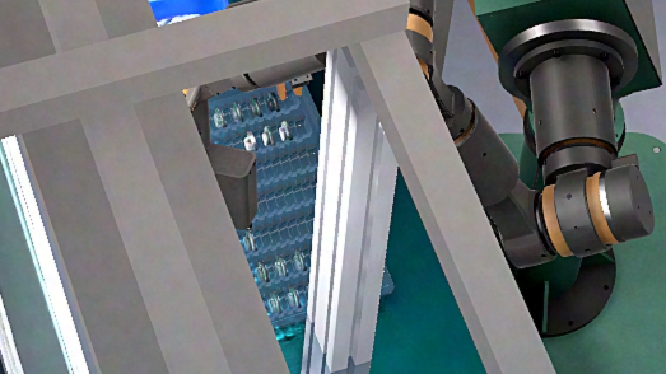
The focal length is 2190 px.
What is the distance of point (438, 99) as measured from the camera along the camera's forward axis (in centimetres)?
229.2

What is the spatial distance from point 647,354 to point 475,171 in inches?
43.69

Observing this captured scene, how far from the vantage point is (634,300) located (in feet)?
11.28

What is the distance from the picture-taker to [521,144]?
3.57m

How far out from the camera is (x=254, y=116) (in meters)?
2.93

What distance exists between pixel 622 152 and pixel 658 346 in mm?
355

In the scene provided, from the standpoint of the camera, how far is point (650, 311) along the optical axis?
342.9 cm

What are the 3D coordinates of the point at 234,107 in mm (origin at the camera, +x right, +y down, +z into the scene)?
(-131, -106, 2920)

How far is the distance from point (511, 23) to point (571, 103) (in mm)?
132

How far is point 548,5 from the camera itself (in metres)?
2.55

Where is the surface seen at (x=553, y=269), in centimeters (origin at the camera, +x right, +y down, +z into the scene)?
(33.6, 12.5, 332.7)

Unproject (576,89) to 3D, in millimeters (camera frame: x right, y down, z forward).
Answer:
(282, -113, 2529)

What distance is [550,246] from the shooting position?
8.170 feet

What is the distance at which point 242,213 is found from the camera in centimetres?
258.4

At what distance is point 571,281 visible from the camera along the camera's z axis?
3406 millimetres
